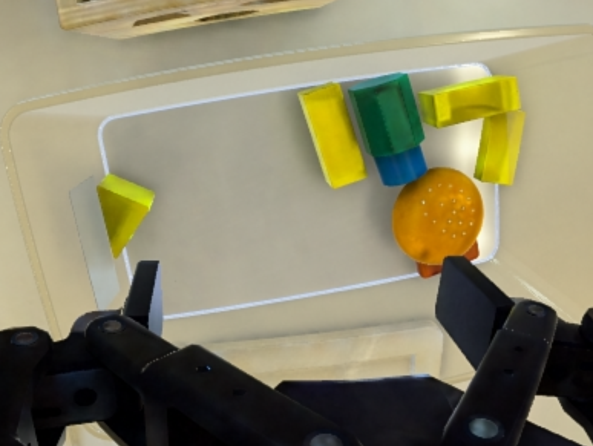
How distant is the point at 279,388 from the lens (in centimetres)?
10.1

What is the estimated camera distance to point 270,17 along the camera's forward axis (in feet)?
1.141

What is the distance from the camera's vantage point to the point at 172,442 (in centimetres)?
9.4

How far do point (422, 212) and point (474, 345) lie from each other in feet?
0.737

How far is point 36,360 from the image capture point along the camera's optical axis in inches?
3.78

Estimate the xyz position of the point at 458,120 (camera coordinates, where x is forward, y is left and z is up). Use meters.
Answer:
(0.358, -0.111, 0.068)

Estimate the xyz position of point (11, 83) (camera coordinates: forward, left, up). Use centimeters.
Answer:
(33.2, 19.3, 9.6)

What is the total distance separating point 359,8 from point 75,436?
1.319 feet

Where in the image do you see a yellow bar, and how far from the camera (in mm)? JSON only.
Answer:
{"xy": [319, 114], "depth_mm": 346}

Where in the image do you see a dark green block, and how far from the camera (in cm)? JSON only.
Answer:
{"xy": [382, 108], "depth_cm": 33.6}

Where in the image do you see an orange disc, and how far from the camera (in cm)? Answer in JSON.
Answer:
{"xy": [420, 216], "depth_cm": 36.5}

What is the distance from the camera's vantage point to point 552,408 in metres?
0.492

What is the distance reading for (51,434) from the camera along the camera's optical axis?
10.6 cm

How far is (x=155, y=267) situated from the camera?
0.148 metres

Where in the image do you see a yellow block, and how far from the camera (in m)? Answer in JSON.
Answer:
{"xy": [469, 101], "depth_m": 0.355}

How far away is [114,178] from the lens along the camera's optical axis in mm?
352
